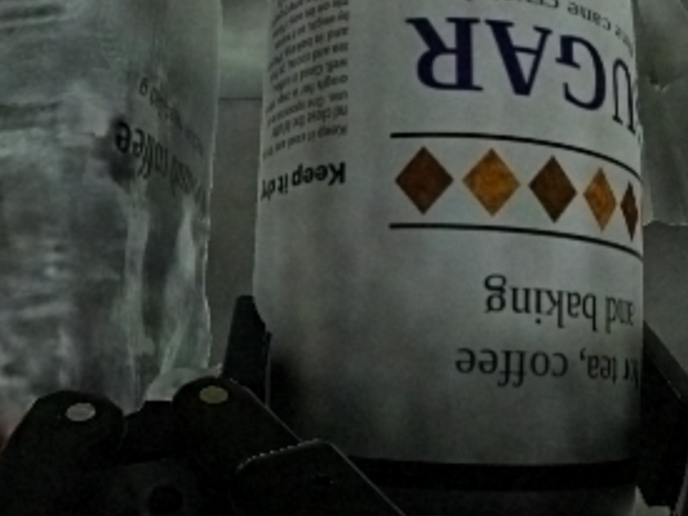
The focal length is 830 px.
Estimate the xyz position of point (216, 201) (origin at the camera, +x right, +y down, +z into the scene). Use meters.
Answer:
(-0.062, -0.028, 0.403)

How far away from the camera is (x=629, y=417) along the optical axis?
0.137 m

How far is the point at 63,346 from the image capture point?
16.1cm

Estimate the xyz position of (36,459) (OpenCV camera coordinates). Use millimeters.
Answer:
(-39, 25, 98)

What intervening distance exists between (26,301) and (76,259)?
0.54 inches

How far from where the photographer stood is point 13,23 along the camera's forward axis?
171 mm

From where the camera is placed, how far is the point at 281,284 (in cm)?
14.2

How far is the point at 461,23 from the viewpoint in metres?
0.133

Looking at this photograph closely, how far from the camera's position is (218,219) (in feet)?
1.316

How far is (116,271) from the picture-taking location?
0.175m

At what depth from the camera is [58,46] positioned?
6.76 inches

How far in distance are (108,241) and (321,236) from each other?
0.198 ft

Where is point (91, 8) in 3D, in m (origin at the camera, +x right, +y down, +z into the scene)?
(-0.055, -0.055, 0.172)

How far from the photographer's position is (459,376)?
0.406ft
